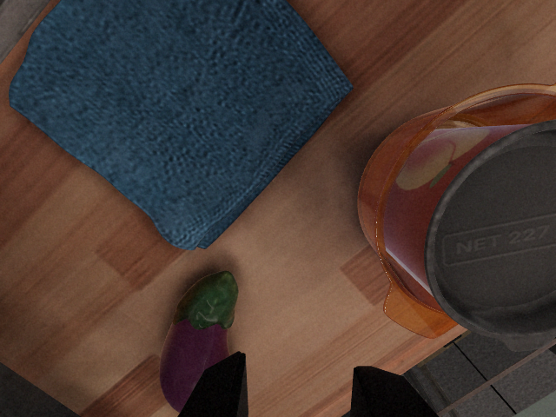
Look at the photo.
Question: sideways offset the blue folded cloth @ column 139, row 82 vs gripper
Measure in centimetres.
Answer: left: 6.2 centimetres

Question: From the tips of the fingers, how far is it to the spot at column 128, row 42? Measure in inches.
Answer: 5.3 inches

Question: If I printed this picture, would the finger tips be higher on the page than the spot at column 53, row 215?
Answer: nope

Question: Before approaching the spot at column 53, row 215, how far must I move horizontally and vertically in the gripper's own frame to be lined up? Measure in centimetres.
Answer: left: 11.4 centimetres; up: 3.5 centimetres

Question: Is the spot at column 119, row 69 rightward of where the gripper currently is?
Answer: nope

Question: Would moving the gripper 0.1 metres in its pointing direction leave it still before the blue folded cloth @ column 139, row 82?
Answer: nope

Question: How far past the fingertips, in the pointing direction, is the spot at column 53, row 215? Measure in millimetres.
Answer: 61 millimetres

